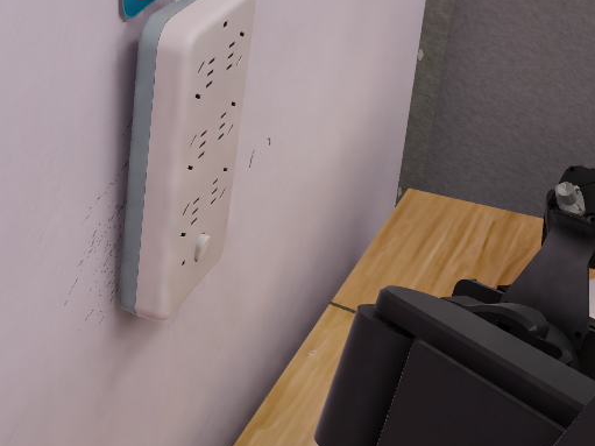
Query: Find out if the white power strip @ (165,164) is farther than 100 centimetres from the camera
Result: No.
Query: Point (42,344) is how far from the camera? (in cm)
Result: Point (42,344) sits 60.1 centimetres from the camera.
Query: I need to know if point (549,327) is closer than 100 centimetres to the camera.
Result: Yes.
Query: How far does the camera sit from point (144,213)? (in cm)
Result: The depth of point (144,213) is 63.8 centimetres.
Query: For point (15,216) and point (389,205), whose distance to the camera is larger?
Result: Looking at point (15,216) and point (389,205), the one further back is point (389,205).
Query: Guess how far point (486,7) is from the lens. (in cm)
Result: The range from the camera to point (486,7) is 132.1 centimetres.
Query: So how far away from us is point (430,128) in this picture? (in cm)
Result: From the lens, point (430,128) is about 140.8 centimetres away.
